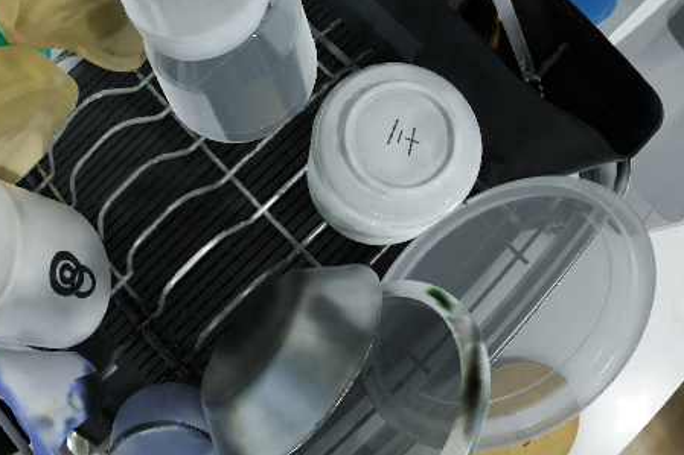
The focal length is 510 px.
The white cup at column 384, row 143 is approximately 75 mm in width.
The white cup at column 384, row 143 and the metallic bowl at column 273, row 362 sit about 103 mm from each other.
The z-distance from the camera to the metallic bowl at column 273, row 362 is 189 mm.
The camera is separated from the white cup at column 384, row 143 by 217 mm.
